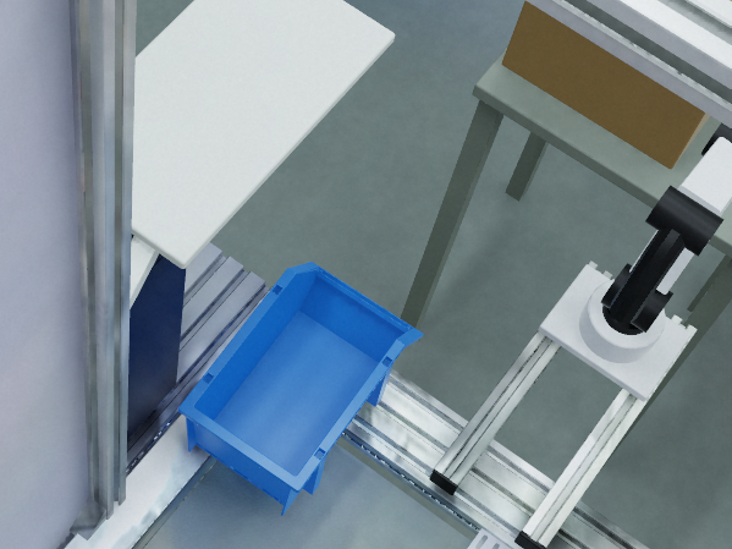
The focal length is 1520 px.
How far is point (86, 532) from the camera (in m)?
1.53
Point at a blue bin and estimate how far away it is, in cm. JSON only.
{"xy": [289, 391], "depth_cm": 161.5}
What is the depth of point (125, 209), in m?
1.04
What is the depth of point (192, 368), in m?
1.64
